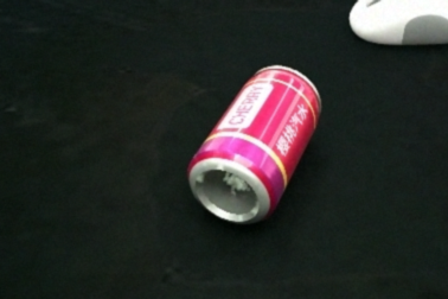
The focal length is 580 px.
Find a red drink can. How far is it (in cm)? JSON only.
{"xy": [232, 160], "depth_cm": 29.0}
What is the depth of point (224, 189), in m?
0.311
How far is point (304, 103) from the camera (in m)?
0.336
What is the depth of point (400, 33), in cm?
46.1
